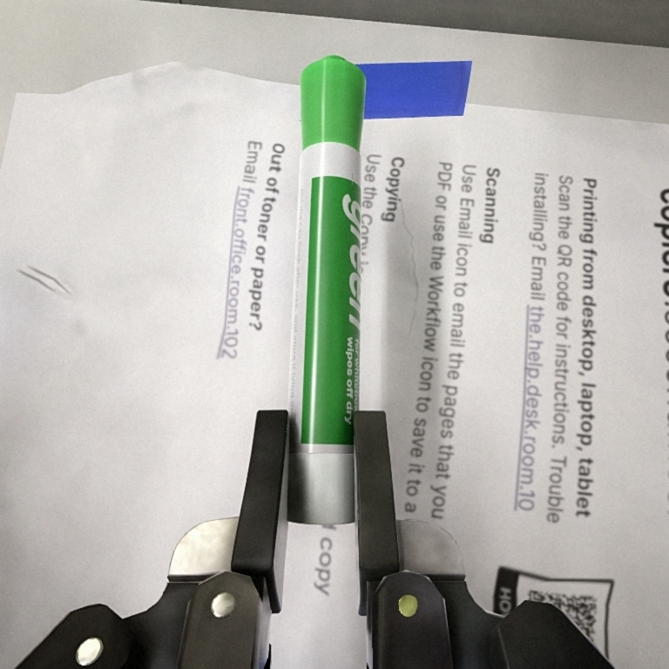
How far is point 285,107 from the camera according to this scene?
0.193 meters

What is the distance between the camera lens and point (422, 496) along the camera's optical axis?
0.164 metres

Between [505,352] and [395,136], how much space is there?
0.293 feet

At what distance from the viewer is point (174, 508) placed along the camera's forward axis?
0.162m

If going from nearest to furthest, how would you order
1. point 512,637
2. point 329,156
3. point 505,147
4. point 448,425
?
point 512,637, point 329,156, point 448,425, point 505,147

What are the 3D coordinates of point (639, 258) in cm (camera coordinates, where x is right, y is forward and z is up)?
(10.8, 18.2, 2.7)

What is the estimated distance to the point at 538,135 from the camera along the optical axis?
19.2cm

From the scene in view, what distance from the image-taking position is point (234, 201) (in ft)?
0.607

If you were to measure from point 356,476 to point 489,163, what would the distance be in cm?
13.6

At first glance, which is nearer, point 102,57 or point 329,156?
point 329,156

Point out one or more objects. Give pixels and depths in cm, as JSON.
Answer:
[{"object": "green marker", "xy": [324, 474], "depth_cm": 11.2}]

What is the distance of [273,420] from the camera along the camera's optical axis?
0.113 meters

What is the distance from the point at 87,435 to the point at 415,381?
4.29 inches

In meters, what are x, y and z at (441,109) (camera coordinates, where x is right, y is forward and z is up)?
(0.040, 0.194, 0.085)

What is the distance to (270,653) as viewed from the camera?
96 mm

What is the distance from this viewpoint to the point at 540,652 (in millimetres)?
76

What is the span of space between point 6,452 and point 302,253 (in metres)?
0.119

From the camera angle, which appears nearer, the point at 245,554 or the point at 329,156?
the point at 245,554
